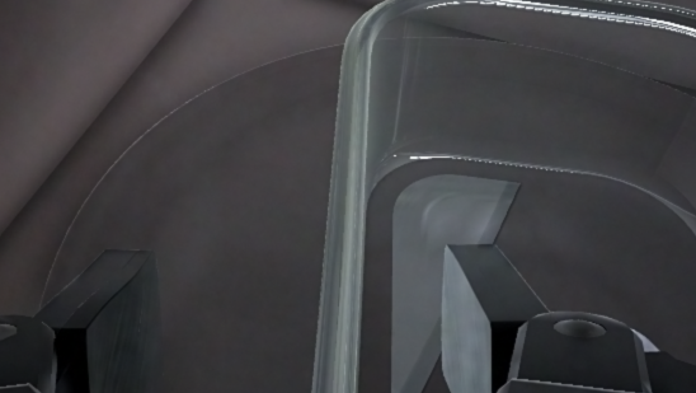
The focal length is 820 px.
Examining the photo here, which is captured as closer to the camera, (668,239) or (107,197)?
(107,197)

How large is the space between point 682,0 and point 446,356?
24.4 centimetres

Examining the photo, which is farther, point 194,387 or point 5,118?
point 5,118

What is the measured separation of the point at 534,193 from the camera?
0.865 feet

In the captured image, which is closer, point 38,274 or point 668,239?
point 38,274

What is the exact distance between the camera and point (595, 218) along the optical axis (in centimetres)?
25.9

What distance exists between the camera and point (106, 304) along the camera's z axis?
3.78 inches

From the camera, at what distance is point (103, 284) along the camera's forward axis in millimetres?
104

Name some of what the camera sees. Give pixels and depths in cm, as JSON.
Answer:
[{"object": "clear container", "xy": [490, 45], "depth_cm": 25.1}]

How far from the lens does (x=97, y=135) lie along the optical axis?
0.274 m

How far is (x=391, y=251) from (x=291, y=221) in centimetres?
3.1

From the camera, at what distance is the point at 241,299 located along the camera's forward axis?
0.218m

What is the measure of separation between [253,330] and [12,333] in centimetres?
13.4

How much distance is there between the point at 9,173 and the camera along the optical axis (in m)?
0.234

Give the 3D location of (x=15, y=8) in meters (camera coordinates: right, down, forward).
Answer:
(-0.087, -0.049, 0.214)

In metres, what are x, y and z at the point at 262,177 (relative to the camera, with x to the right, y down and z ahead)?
(-0.027, -0.006, 0.253)

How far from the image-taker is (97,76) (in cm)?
27.2

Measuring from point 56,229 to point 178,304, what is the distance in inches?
2.12
